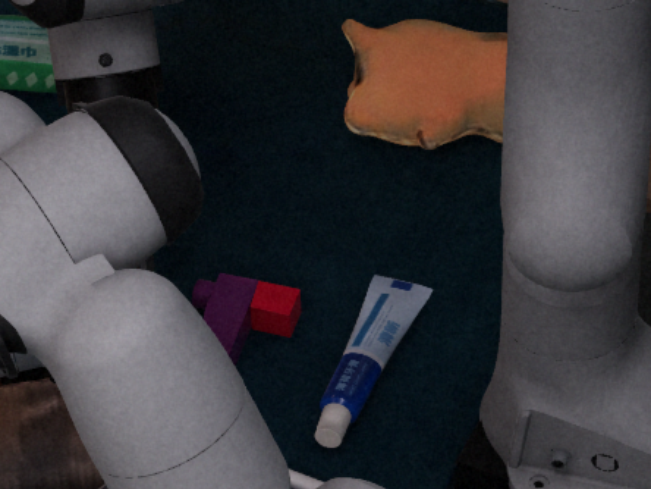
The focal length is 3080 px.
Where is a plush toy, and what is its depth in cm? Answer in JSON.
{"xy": [437, 93], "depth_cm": 278.3}
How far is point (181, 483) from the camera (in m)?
1.952
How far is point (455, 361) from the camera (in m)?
2.694
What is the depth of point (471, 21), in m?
2.966
